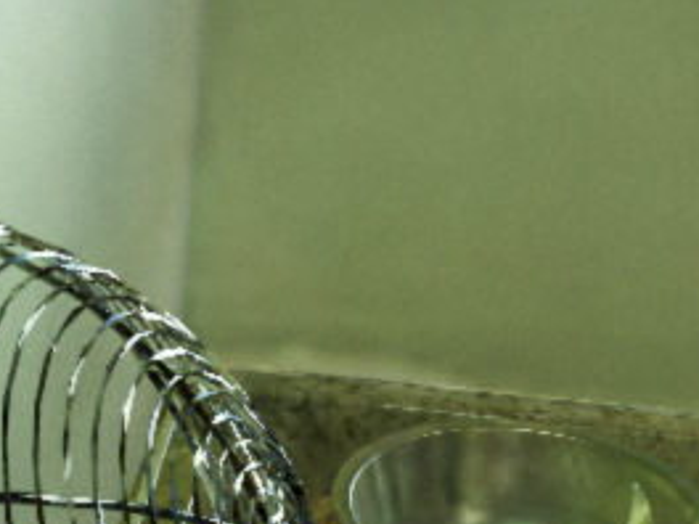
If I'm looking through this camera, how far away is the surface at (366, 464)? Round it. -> 0.73 metres
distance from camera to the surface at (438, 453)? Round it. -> 0.76 metres
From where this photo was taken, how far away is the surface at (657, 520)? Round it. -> 0.73 metres
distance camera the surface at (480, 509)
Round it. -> 0.76 metres
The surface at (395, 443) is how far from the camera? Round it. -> 0.74 metres
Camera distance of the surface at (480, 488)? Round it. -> 0.76 metres
